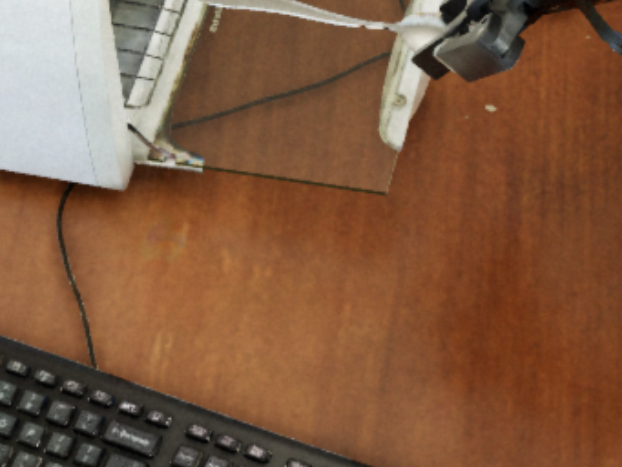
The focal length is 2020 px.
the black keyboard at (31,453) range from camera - 1.21 meters
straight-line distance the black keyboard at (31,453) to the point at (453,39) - 0.35 meters
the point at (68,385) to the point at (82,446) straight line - 0.04 meters
